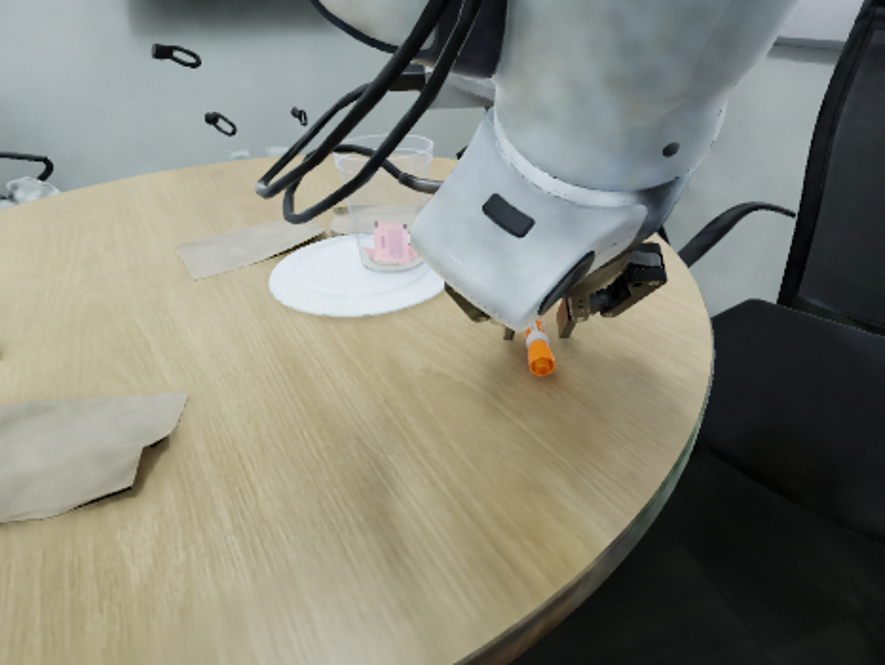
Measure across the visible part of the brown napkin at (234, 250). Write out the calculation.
True size: about 15.6 cm
Edges: (184, 263), (324, 228)
Size in the image = sqrt((324 - 184)^2 + (263 - 228)^2) = 144 px
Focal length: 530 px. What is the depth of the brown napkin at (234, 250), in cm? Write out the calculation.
Depth = focal length * true size / size in the image = 530 * 15.6 / 144 = 57.4 cm
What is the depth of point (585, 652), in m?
0.917
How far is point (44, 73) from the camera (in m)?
1.626
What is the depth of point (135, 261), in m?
0.579
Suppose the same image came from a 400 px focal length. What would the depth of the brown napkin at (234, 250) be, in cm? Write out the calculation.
Depth = focal length * true size / size in the image = 400 * 15.6 / 144 = 43.3 cm
